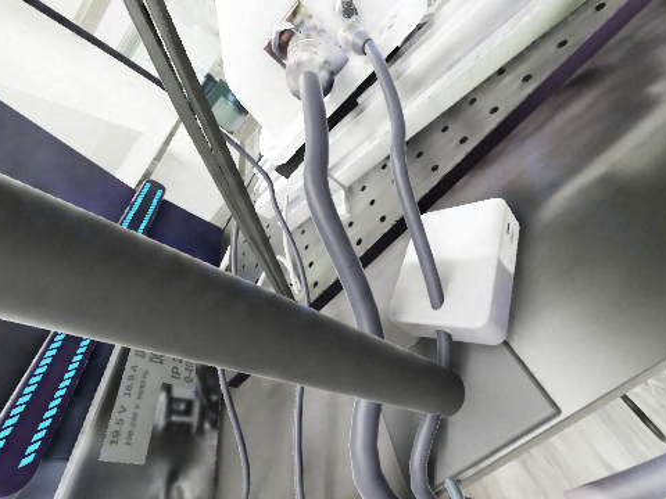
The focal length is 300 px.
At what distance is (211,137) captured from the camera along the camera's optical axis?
0.389ft

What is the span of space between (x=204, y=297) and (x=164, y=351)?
14 millimetres

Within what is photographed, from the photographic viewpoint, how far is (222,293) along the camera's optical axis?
7.0 cm

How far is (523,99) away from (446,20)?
0.265 ft

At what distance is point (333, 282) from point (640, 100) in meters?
0.20

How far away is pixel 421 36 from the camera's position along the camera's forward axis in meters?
0.21

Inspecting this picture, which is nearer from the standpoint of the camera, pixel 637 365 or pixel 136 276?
pixel 136 276

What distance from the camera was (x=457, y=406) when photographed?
128 millimetres

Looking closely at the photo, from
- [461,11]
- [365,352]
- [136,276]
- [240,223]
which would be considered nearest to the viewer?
[136,276]

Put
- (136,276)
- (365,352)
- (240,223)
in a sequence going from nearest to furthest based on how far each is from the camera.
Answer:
(136,276), (365,352), (240,223)

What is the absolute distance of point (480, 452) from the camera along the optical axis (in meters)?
0.12

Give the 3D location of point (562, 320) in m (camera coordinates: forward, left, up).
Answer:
(0.119, -0.098, -0.030)

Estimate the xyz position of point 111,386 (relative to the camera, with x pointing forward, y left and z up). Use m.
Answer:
(0.249, 0.165, -0.104)

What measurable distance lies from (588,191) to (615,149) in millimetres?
25

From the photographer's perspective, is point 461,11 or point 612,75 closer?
point 612,75

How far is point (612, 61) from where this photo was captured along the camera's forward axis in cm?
15.3

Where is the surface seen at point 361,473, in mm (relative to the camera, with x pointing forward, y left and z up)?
(121, -13, -90)

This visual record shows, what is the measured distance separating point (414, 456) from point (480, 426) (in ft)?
0.10

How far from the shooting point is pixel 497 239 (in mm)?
132

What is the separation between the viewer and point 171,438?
0.25 metres

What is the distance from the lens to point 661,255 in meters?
0.10

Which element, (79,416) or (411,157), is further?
(79,416)

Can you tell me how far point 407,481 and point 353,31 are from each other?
246mm
